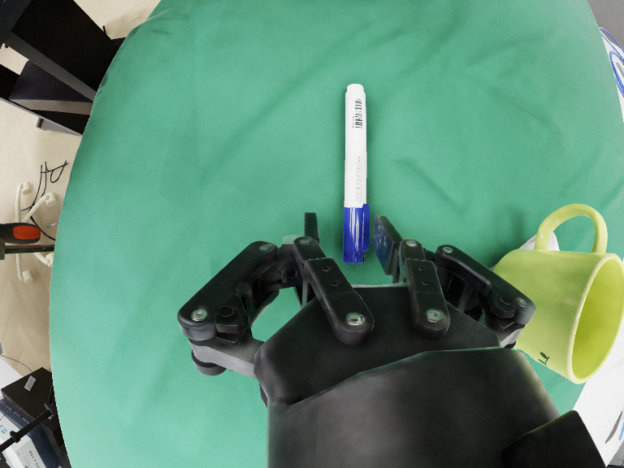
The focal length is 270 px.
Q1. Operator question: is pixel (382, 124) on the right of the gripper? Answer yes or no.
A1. Yes.

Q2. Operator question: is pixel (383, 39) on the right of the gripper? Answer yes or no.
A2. Yes.

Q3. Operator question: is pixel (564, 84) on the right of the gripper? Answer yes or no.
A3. Yes.

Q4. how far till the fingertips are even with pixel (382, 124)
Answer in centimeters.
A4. 4.8cm.

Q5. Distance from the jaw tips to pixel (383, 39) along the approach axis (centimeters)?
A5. 8.8cm.

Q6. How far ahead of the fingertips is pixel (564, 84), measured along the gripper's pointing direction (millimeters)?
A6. 97mm.

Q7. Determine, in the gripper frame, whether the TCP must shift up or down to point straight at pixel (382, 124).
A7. Up.

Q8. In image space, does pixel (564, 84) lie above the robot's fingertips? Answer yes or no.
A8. Yes.

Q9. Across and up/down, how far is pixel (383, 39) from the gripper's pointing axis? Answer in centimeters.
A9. Right 4.5cm; up 14.1cm.

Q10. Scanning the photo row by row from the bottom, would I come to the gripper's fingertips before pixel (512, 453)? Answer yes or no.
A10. No.

